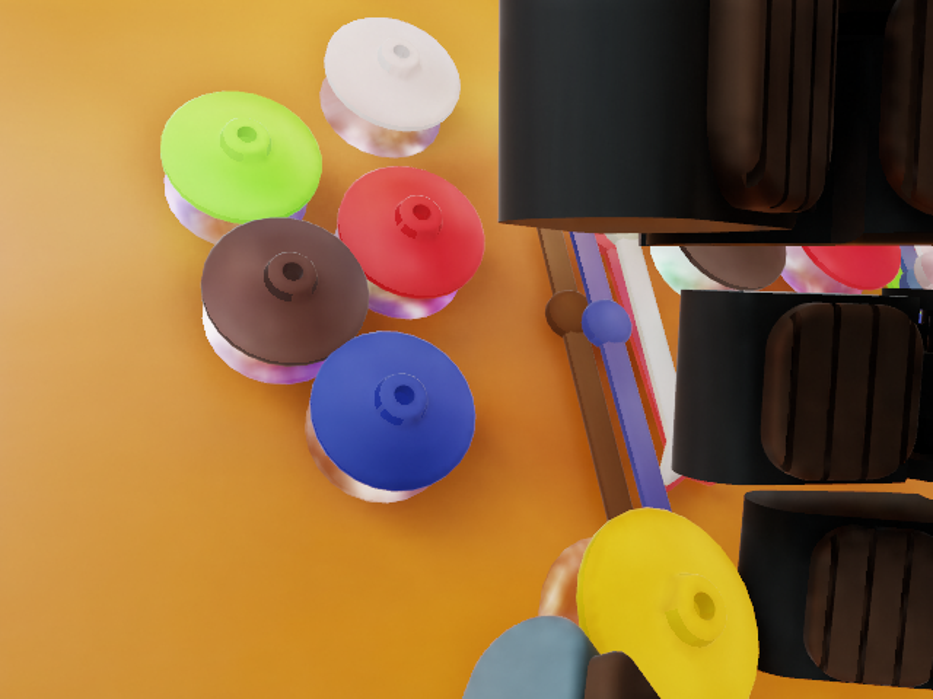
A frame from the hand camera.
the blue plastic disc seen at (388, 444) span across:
2.5 cm
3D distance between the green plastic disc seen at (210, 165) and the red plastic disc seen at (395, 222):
2.9 cm
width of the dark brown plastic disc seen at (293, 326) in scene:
2.5 cm
